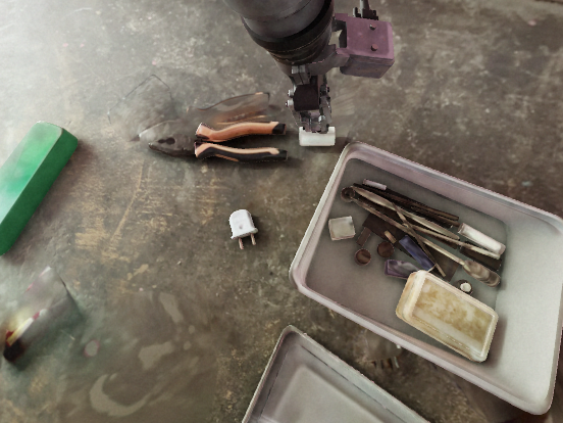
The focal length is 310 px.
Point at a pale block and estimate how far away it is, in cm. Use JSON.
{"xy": [346, 225], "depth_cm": 40.7}
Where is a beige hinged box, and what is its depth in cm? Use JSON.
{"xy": [464, 313], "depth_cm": 34.6}
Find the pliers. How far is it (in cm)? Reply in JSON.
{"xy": [171, 141], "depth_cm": 47.7}
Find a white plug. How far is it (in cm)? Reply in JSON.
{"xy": [239, 220], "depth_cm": 42.7}
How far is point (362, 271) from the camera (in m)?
0.404
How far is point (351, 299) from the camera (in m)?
0.392
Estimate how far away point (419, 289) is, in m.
0.345
